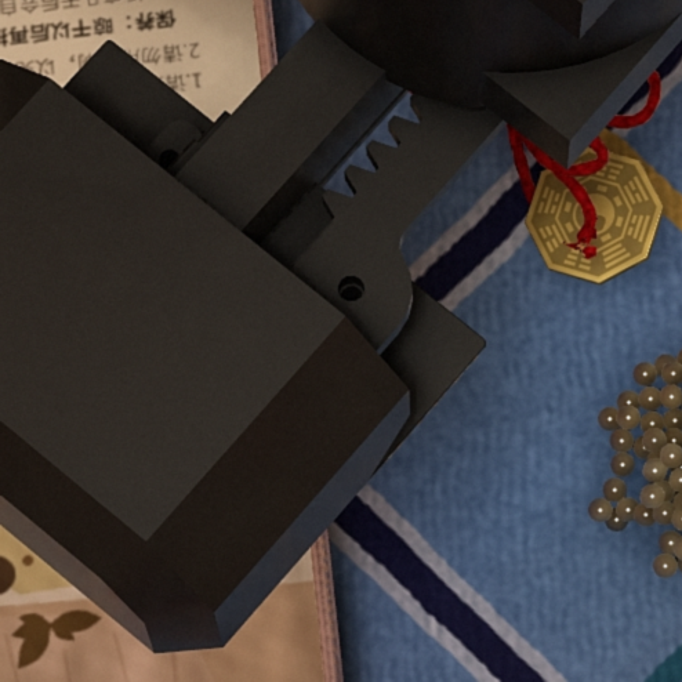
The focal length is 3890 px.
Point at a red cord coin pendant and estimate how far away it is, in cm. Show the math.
Location: (594, 239)
Edge pixels: (527, 199), (660, 220)
Size in the image = √((660 − 527)² + (220 − 199)²) = 135 px
Real size ≈ 2.5 cm
Depth = focal length × real size ÷ size in the image = 3890 × 2.5 ÷ 135 = 72.0 cm
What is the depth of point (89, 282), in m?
0.429
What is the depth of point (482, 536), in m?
0.690
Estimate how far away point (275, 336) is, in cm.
42.8
